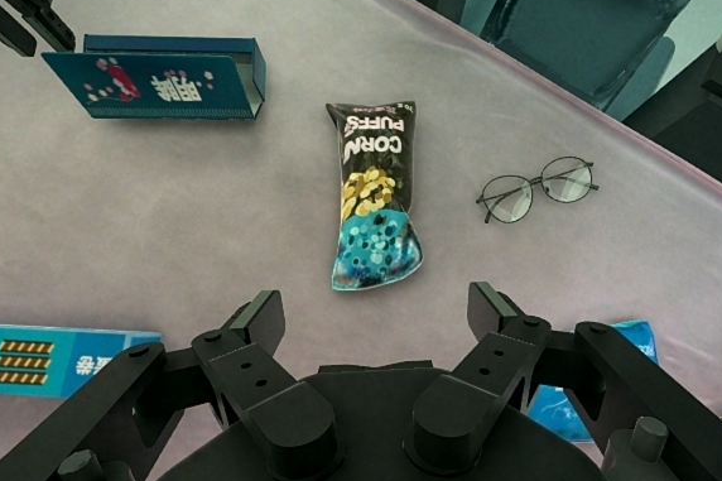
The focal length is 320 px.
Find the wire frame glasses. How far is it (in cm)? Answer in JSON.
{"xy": [567, 178], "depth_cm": 34.0}
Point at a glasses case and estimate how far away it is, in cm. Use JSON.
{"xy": [162, 68], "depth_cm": 27.7}
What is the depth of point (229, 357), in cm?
7.9
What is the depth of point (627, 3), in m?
0.39
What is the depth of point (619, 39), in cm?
43.2
